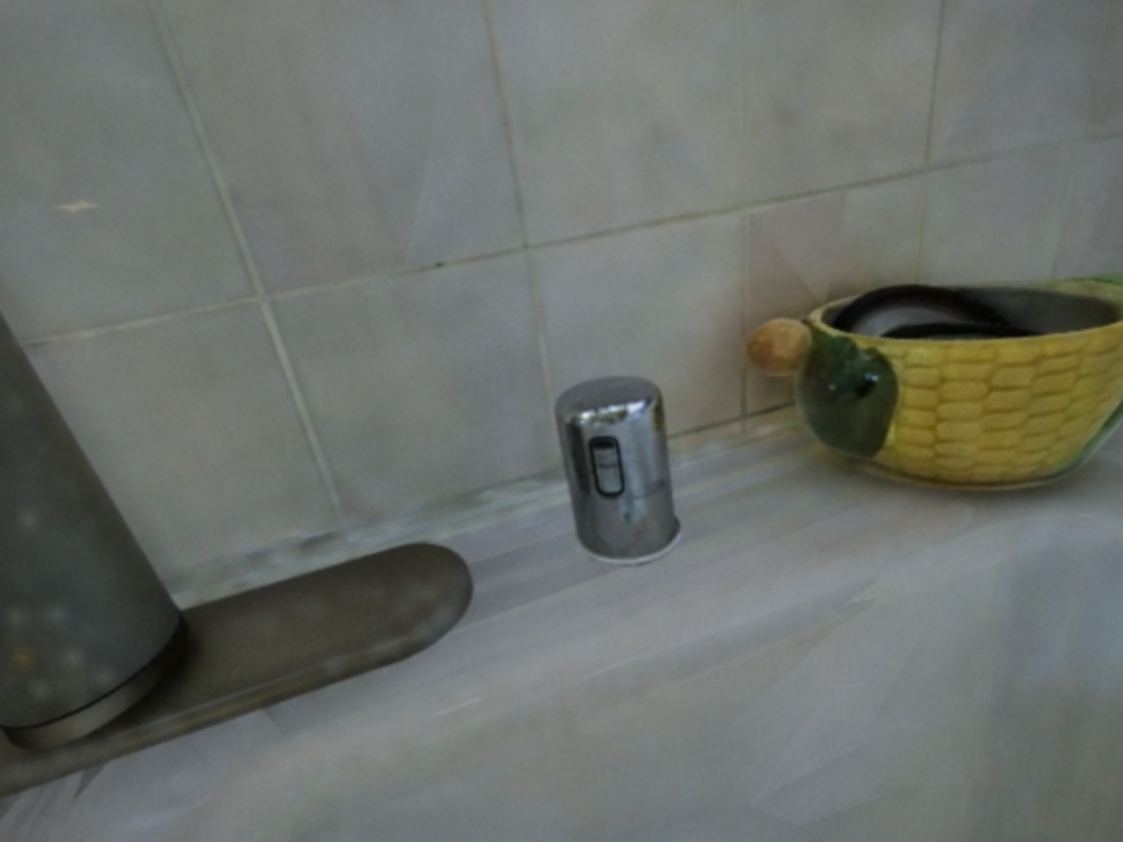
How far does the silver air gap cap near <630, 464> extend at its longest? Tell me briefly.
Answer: About 3.0 inches, I think.
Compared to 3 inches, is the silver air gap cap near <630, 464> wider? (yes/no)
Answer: no
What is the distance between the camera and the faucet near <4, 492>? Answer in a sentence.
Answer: I'd estimate 5.4 inches.
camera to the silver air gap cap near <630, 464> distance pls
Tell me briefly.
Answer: Around 7.3 inches.
